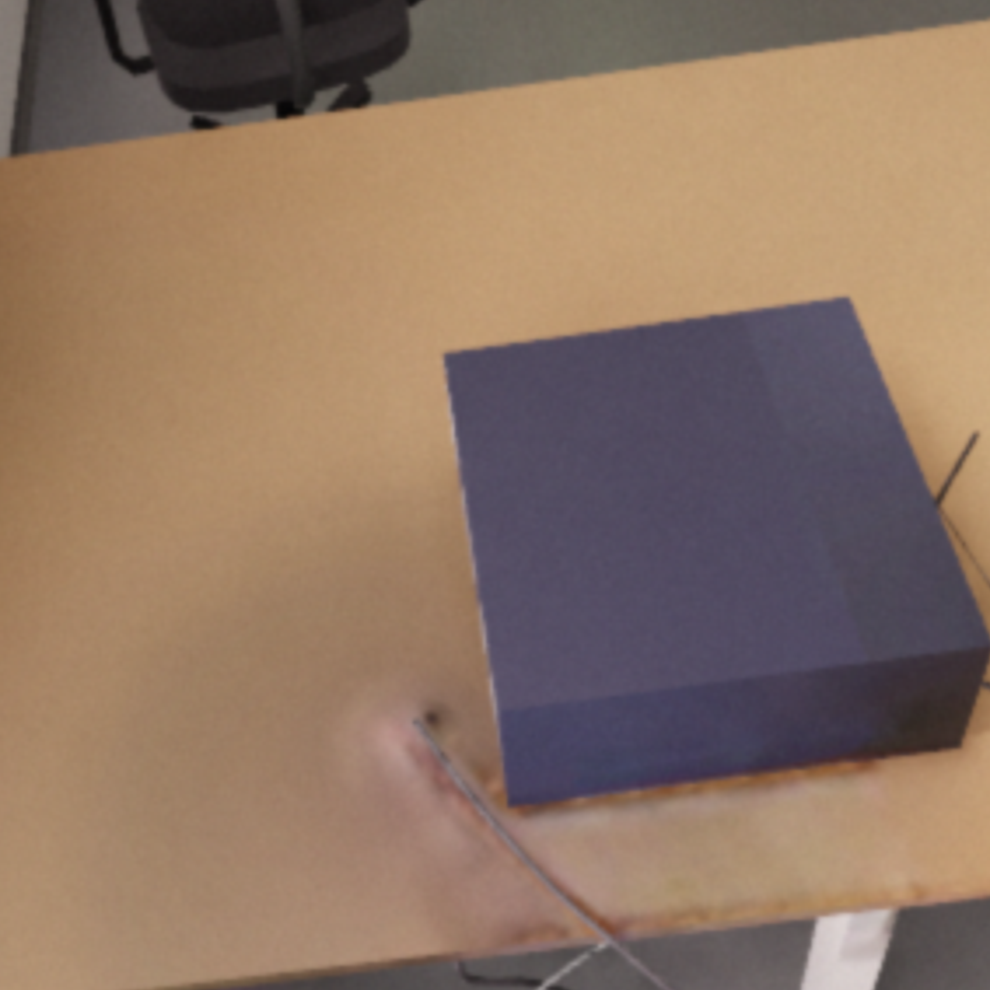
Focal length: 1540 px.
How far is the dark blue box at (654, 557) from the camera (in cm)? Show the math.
True span ≈ 41.3 cm
Edge pixels: (476, 582), (940, 517)
Apparent span = √((940 - 476)² + (582 - 517)²) = 469 px
Depth = focal length · true span / apparent span = 1540 · 41.3 / 469 = 135.6 cm
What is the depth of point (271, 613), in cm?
158.5
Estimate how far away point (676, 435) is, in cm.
145.9
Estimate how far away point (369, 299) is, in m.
1.877
